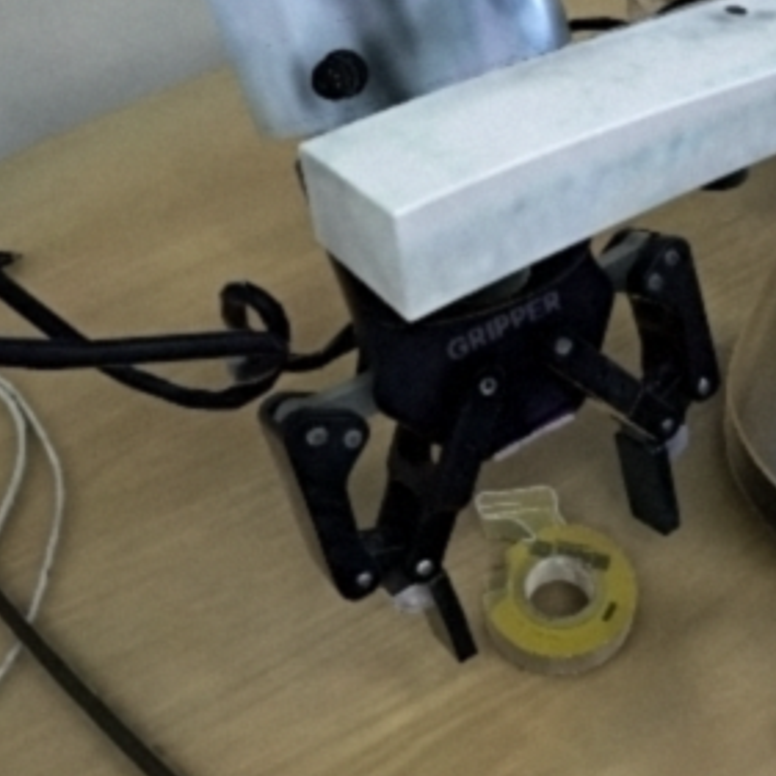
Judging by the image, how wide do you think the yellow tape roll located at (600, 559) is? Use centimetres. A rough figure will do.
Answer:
5 cm.
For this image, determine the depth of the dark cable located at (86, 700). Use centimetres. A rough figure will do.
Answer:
31 cm.
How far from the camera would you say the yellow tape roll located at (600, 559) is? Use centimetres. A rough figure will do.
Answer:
32 cm.
